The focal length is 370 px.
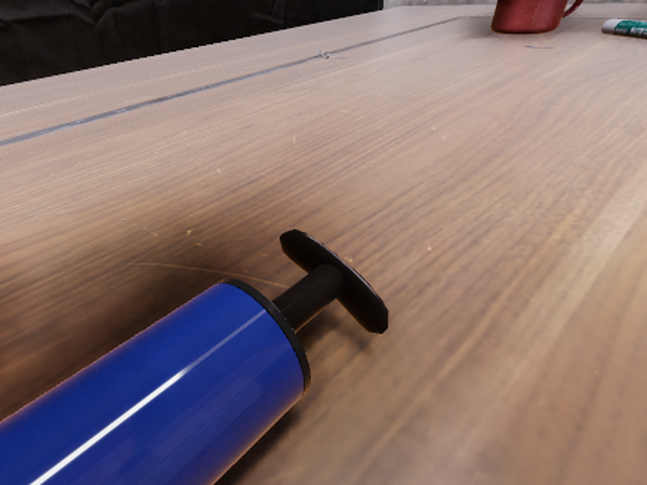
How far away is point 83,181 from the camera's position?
202 mm

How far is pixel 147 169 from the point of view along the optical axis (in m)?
0.22

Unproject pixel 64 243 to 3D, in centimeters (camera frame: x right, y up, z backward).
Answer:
(-12.3, 0.0, -15.1)

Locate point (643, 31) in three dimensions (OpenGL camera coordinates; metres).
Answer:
(0.350, 0.244, -0.530)

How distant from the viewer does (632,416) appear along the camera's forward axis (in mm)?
114

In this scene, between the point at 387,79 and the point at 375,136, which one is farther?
the point at 387,79

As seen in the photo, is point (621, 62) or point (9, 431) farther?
point (621, 62)

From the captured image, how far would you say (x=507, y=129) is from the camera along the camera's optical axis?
28.5 centimetres

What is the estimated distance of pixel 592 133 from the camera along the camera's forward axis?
0.28 m

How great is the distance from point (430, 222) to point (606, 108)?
0.719 feet

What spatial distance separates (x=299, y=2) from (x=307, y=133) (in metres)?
0.70

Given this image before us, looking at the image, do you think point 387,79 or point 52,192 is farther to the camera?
point 387,79

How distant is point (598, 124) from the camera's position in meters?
0.29

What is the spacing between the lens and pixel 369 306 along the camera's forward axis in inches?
4.42

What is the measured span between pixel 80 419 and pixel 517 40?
652 mm

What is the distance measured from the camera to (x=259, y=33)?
743 millimetres

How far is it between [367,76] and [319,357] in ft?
1.22
